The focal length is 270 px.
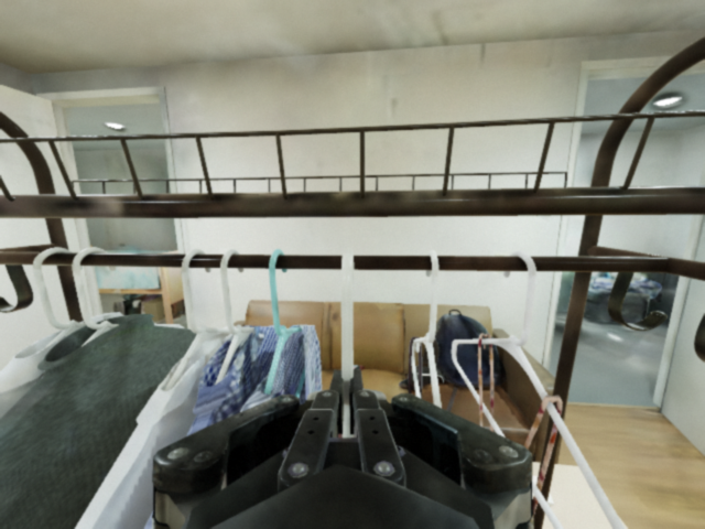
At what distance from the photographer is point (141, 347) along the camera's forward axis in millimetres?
393

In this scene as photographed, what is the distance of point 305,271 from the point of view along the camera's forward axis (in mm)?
2116

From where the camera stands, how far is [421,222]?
196.0 cm

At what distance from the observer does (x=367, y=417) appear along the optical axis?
10.6cm

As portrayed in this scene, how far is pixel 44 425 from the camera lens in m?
0.268

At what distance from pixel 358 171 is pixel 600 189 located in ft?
6.152

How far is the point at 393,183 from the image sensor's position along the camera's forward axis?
1931 millimetres

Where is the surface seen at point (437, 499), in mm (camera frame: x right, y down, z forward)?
(24, 66, 76)

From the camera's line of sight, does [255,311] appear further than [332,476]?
Yes

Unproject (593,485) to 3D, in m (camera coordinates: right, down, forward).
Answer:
(0.175, 0.161, 0.197)

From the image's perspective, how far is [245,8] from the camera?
4.638 feet

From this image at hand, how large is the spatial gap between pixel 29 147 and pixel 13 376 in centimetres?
34.5

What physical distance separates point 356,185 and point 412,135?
51.1 cm

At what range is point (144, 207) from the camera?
0.198m

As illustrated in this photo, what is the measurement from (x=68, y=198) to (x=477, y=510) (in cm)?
30.3

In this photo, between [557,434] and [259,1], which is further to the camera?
[259,1]

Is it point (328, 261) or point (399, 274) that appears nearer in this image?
point (328, 261)
